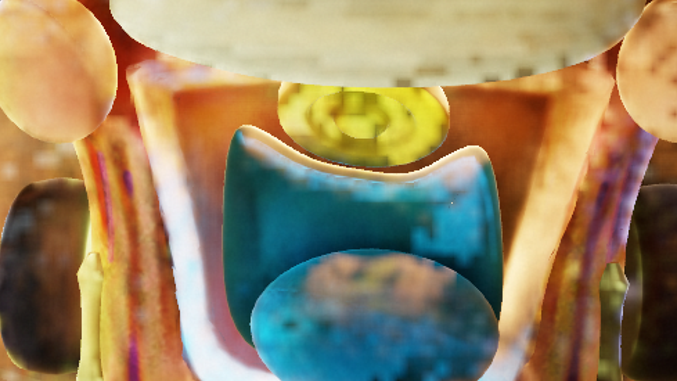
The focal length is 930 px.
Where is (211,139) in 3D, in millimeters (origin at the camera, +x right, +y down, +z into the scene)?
(-16, -7, 120)

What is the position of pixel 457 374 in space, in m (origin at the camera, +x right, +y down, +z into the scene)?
(0.012, 0.019, 0.094)

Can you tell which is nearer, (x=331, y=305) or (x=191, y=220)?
(x=331, y=305)

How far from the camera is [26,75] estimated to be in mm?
87

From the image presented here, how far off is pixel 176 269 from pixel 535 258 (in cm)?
4.0

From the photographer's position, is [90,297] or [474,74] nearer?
[474,74]

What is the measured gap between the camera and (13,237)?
12.2 cm

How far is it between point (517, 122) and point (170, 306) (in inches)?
1.99

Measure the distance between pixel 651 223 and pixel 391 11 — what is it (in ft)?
0.198

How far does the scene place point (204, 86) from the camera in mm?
117

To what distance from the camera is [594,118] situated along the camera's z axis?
0.318 ft

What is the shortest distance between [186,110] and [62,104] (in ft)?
0.110

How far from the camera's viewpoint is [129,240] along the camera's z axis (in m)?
0.100

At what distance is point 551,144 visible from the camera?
0.371 feet

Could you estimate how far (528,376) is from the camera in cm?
9.9

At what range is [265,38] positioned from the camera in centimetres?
7.9

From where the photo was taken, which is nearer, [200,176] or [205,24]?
[205,24]

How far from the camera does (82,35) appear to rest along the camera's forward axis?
88mm

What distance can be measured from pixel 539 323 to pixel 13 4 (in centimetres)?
6.2

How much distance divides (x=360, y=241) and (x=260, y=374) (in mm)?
24

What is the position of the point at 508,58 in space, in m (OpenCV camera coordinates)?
(0.015, -0.011, 0.080)
